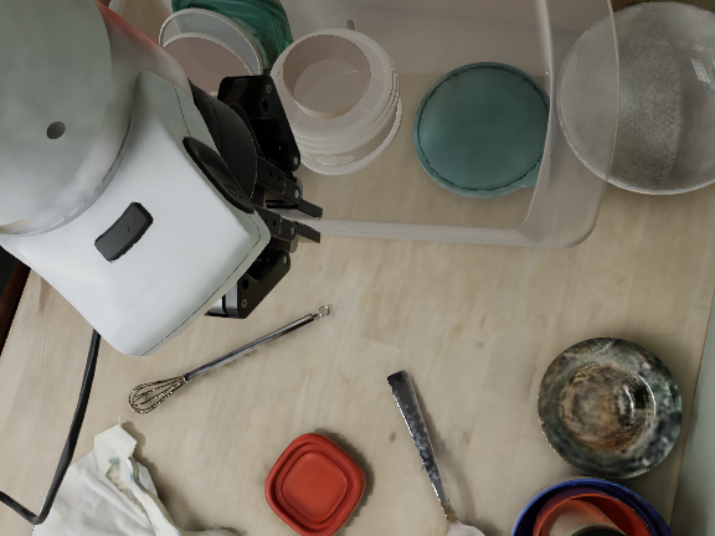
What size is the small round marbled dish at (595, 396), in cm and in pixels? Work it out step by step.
Physical size ≈ 9.6 cm
Edge pixels: (537, 408), (682, 408)
Apparent size = 682 - 537 = 145 px
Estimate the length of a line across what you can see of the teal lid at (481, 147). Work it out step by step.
Physical size ≈ 11.2 cm
Edge pixels: (481, 62), (481, 198)
Apparent size = 198 - 62 = 136 px
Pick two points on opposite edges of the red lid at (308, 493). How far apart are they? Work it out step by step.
Physical size ≈ 6.8 cm
Edge pixels: (286, 523), (343, 448)
Apparent size = √((343 - 286)² + (523 - 448)²) = 94 px
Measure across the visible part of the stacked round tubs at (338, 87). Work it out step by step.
Physical size ≈ 10.1 cm
Edge pixels: (318, 31), (366, 166)
Apparent size = √((366 - 318)² + (166 - 31)²) = 143 px
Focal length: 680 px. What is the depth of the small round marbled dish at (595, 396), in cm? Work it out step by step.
Depth = focal length · physical size / apparent size = 680 · 9.6 / 145 = 45.0 cm
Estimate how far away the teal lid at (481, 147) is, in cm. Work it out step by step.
Depth = focal length · physical size / apparent size = 680 · 11.2 / 136 = 56.0 cm
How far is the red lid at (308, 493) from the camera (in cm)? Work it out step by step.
Depth = focal length · physical size / apparent size = 680 · 6.8 / 94 = 49.2 cm
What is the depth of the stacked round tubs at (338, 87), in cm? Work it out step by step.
Depth = focal length · physical size / apparent size = 680 · 10.1 / 143 = 48.0 cm
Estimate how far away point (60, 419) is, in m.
0.549
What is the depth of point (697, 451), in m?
0.453
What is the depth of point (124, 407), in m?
0.543
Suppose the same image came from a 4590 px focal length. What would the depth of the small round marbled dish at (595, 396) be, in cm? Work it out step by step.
Depth = focal length · physical size / apparent size = 4590 · 9.6 / 145 = 303.9 cm
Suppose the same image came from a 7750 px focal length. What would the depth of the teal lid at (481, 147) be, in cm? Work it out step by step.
Depth = focal length · physical size / apparent size = 7750 · 11.2 / 136 = 638.2 cm
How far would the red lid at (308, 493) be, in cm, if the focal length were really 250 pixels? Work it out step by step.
Depth = focal length · physical size / apparent size = 250 · 6.8 / 94 = 18.1 cm
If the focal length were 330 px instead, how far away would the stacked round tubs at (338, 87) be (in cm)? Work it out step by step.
Depth = focal length · physical size / apparent size = 330 · 10.1 / 143 = 23.3 cm
